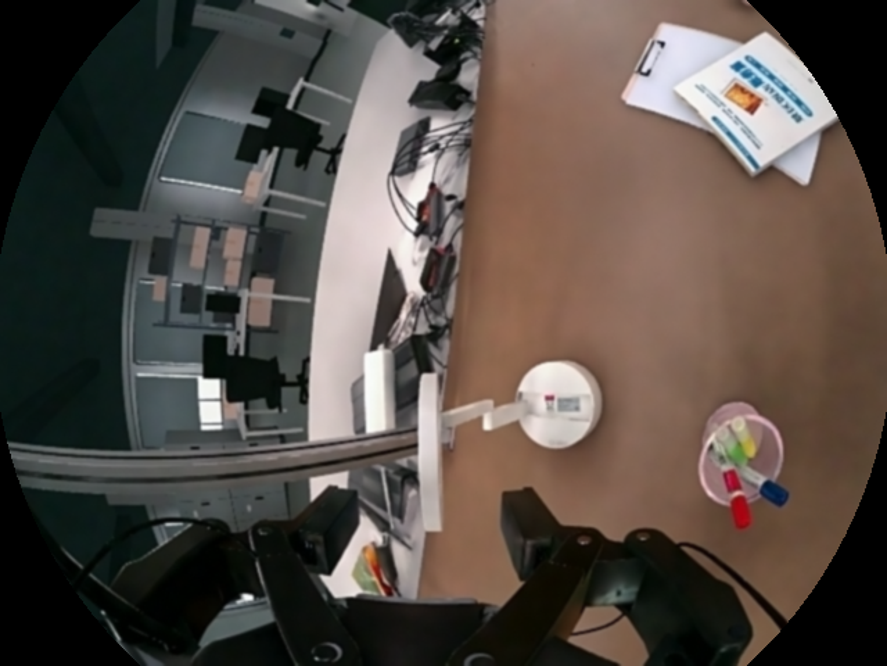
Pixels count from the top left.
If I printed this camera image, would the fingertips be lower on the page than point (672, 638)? No.
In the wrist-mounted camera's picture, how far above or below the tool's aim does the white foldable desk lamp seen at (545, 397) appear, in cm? 2.5 cm up in the wrist view.
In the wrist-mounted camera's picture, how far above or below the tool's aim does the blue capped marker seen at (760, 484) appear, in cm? 4.8 cm down in the wrist view.
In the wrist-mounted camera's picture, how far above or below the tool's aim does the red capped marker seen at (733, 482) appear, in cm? 5.0 cm down in the wrist view.
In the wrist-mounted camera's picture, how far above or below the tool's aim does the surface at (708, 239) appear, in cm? 21.0 cm up in the wrist view.
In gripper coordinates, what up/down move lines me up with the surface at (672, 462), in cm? It's 5.9 cm down in the gripper's frame.
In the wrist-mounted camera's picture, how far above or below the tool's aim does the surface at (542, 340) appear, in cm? 10.6 cm up in the wrist view.
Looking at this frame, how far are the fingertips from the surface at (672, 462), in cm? Looks like 33.4 cm.
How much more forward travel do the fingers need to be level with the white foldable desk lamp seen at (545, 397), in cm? Roughly 26.3 cm ahead of the tips.
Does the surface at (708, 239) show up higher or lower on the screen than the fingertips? The surface at (708, 239) is higher in the image.
